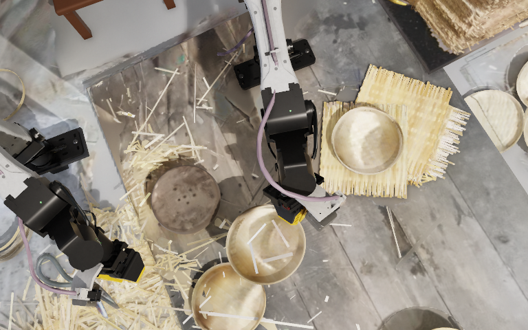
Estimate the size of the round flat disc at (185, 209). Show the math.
Actual size ≈ 15.5 cm
Edge pixels: (185, 165), (185, 234)
Size in the image = 234 − 165 = 69 px
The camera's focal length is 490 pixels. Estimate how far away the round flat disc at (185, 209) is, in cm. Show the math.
Distance from the camera = focal length × actual size ÷ size in the image = 490 × 15.5 ÷ 69 = 110.1 cm
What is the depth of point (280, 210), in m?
0.940
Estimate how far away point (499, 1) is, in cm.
102.5
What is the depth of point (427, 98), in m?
1.173
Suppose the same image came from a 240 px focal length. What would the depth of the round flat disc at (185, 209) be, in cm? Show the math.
Distance from the camera = focal length × actual size ÷ size in the image = 240 × 15.5 ÷ 69 = 53.9 cm
